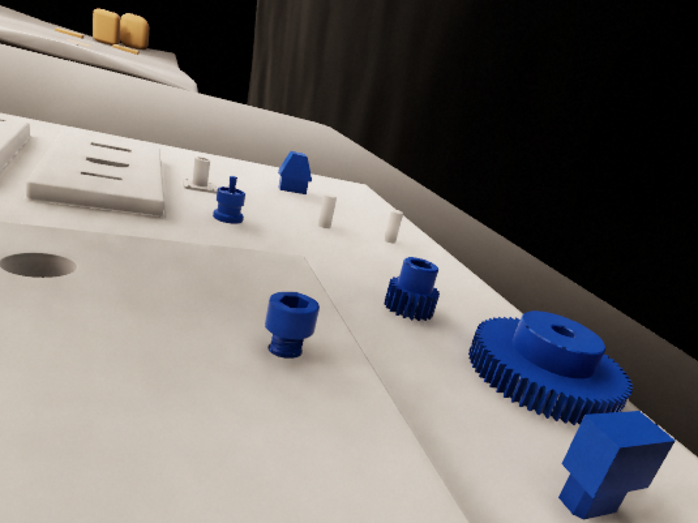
### I want to know how far the small blue bolt @ 294,312 is from the camera. (in centimeters) Number only.
13.0

### Can you see whether the point at 530,307 or the point at 185,313 is farther from the camera?
point at 530,307

### If I'm looking through this camera, how far away is the point at 268,162 (centimeters)? Number only.
47.8

### How far is the point at 29,337 from me, looking through this camera (centimeters)? Number only.
12.5

### What is the distance between the small blue bolt @ 294,312 and the point at 11,371, measured point to point (centimeters)? Number only.
5.6

### In this picture, how far from the camera is the point at 608,350 (centimeters)? Number only.
24.1

